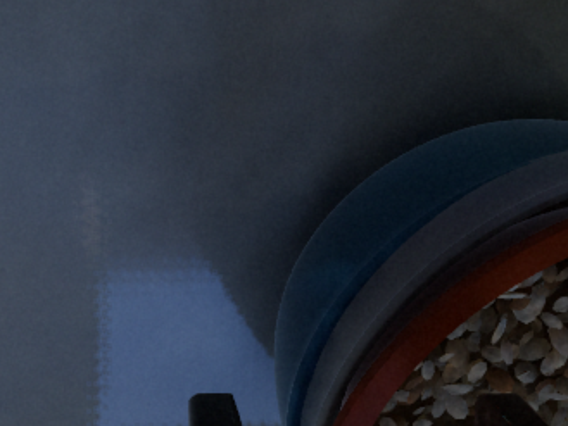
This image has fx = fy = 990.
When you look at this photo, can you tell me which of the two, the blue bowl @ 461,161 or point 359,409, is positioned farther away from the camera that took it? I'd go with the blue bowl @ 461,161.
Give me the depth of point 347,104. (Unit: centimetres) Approximately 22.4 centimetres.
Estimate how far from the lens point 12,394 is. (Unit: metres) 0.235 metres or so.
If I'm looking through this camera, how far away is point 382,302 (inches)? About 7.1 inches.
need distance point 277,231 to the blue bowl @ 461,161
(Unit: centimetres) About 4.9 centimetres, straight-line.
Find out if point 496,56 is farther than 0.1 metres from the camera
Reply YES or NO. YES.
